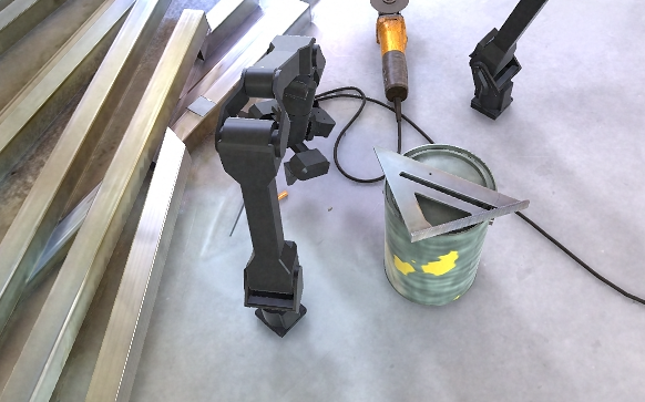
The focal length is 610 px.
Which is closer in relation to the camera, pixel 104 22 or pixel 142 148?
pixel 142 148

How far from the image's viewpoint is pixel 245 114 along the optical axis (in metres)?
1.28

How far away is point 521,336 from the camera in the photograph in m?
0.98

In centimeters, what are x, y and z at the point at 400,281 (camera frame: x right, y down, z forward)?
(13.1, 13.5, 100.2)

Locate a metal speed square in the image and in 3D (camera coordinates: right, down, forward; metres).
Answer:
(419, 227), at (0.134, 0.037, 0.828)

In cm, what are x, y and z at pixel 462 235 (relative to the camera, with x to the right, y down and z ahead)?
(19.6, 4.8, 83.8)

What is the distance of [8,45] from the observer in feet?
4.87

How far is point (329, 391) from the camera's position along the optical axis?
959mm

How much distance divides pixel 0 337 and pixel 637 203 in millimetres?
1161

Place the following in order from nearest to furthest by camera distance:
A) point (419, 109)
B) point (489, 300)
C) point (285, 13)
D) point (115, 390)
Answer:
point (115, 390) → point (489, 300) → point (419, 109) → point (285, 13)

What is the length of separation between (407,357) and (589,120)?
24.95 inches

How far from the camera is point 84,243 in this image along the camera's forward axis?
41.41 inches

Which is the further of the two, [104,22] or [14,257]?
[104,22]

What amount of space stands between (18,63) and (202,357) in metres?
0.89

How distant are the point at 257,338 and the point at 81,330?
307 millimetres

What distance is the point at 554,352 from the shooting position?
3.146 feet

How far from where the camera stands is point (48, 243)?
1.14 meters

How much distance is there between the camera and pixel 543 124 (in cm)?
122.4
